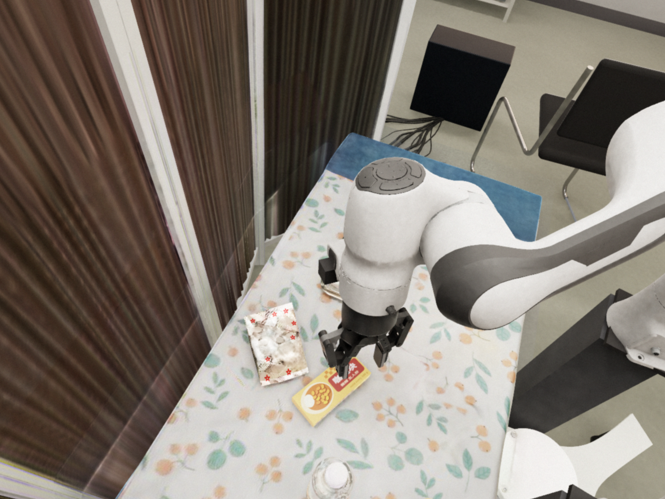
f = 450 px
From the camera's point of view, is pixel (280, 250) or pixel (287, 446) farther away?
It would be pixel (280, 250).
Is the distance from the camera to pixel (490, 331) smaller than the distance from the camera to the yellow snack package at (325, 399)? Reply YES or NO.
NO
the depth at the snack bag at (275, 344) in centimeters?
Roughly 88.9 cm.
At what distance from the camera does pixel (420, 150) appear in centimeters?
Pixel (420, 150) sits about 239.8 cm away.
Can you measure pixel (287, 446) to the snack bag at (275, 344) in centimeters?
Roughly 19.0 cm.
